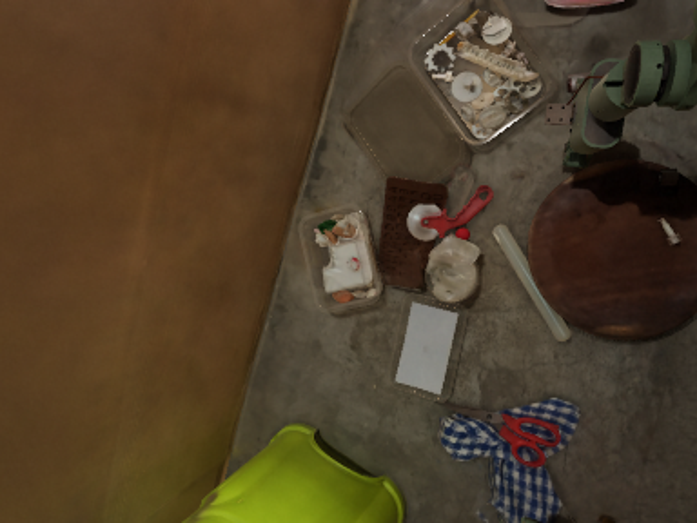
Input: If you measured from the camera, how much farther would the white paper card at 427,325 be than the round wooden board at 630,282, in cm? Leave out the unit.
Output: 17.1
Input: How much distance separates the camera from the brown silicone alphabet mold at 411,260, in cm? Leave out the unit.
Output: 99.2
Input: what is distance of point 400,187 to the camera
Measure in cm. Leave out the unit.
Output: 98.5
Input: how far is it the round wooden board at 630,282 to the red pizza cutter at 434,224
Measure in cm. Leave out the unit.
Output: 33.7
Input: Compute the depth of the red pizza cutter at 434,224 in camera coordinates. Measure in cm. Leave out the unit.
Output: 97.8
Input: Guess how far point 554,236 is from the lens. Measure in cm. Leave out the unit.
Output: 87.0
